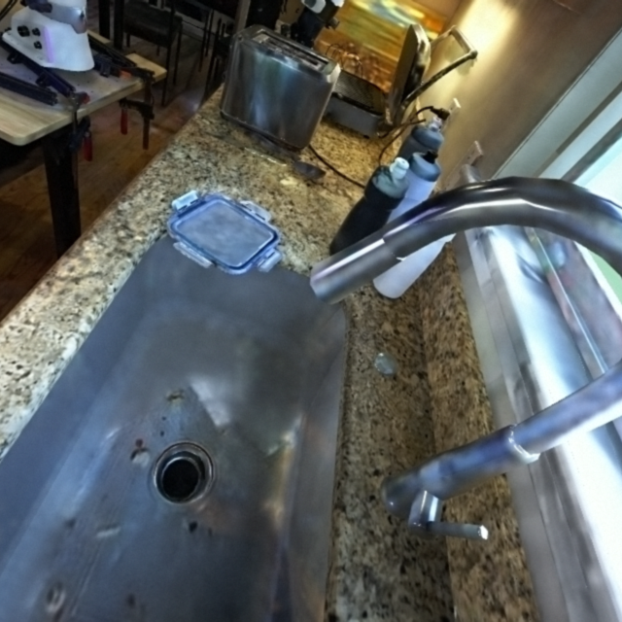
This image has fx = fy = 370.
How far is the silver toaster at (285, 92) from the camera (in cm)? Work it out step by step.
Physical size ~ 25.9 cm
Edge pixels: (227, 65), (324, 110)
Apparent size = sqrt((324 - 227)**2 + (110 - 65)**2) = 107 px
Depth = focal length * physical size / apparent size = 370 * 25.9 / 107 = 89.6 cm
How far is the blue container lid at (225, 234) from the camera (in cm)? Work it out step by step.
Physical size ~ 21.0 cm
Edge pixels: (167, 225), (277, 242)
Apparent size = sqrt((277 - 167)**2 + (242 - 225)**2) = 111 px
Depth = focal length * physical size / apparent size = 370 * 21.0 / 111 = 70.0 cm
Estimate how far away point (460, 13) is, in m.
1.270
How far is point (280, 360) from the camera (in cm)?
87.7
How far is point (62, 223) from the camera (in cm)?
120.8
